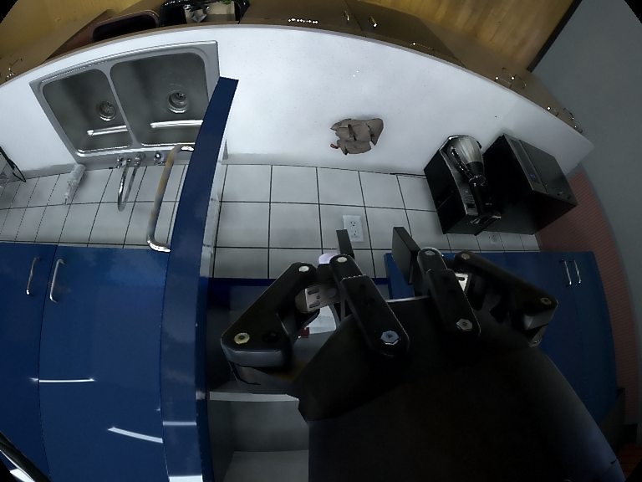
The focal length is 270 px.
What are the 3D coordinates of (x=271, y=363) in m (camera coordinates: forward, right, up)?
(0.079, -0.016, -0.040)

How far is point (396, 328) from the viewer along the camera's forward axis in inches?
3.01

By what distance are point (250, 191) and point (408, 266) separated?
1014 mm

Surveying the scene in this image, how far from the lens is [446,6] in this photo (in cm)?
103.6

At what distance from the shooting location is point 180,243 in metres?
0.135

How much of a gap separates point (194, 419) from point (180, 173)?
116.6cm

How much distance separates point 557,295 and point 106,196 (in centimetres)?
191.0

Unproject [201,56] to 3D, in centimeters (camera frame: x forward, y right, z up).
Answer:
(63.0, -37.1, 57.0)

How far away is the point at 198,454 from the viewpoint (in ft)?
0.304

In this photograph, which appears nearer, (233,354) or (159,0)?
(233,354)

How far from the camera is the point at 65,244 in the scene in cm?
79.8

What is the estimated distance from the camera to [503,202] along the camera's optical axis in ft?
3.206

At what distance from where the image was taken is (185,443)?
93 mm

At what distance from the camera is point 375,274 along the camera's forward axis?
1.013 m

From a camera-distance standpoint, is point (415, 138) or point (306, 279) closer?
point (306, 279)

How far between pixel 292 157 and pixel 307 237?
1.199ft

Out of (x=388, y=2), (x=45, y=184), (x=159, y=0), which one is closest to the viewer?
(x=159, y=0)
